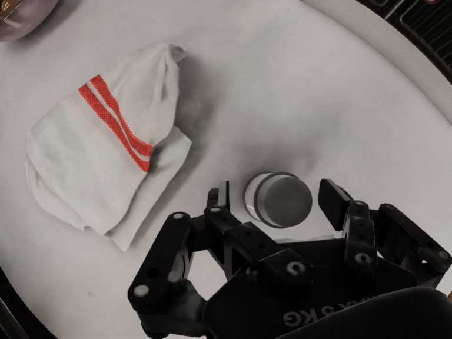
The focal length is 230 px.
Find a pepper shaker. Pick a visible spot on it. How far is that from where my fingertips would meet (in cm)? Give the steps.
Where the fingertips would meet: pixel (273, 189), depth ~ 16.7 cm
Pepper shaker: pixel (269, 195), depth ~ 12.6 cm
Forward = object depth - fingertip depth = 12.6 - 16.7 = -4.1 cm
Right of the fingertips ~ -1.1 cm
Down from the fingertips ~ 0.0 cm
Distance = sqrt(forward**2 + right**2 + down**2) = sqrt((-4.1)**2 + (-1.1)**2 + 0.0**2) = 4.2 cm
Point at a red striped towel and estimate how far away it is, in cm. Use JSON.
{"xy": [128, 145], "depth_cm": 16.4}
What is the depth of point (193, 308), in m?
0.07
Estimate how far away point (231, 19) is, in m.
0.21
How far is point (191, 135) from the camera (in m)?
0.20
